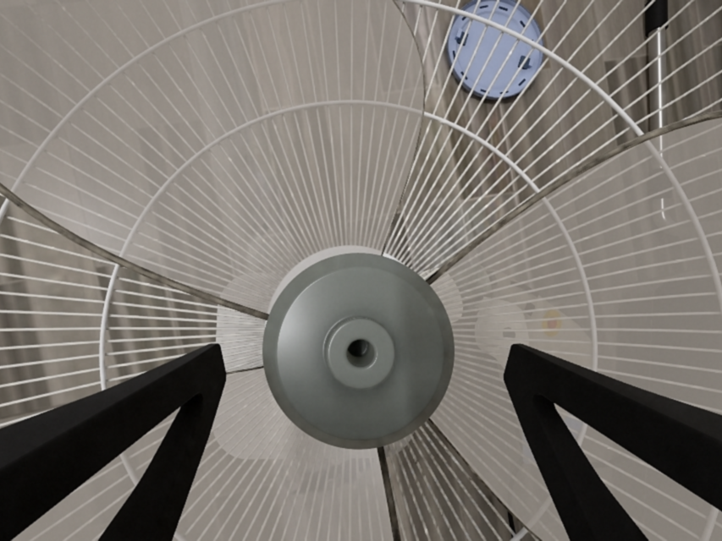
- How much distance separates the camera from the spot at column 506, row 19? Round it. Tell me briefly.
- Roughly 35 cm.
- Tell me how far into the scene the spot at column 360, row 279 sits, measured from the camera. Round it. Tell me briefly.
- Depth: 10 cm.
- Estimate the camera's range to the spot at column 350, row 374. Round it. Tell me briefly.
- The depth is 9 cm.
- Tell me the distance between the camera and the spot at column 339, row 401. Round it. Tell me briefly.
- Roughly 10 cm from the viewpoint.
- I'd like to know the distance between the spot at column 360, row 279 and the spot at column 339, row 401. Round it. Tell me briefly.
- approx 4 cm
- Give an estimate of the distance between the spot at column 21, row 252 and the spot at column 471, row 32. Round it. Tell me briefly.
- I'd say 53 cm.
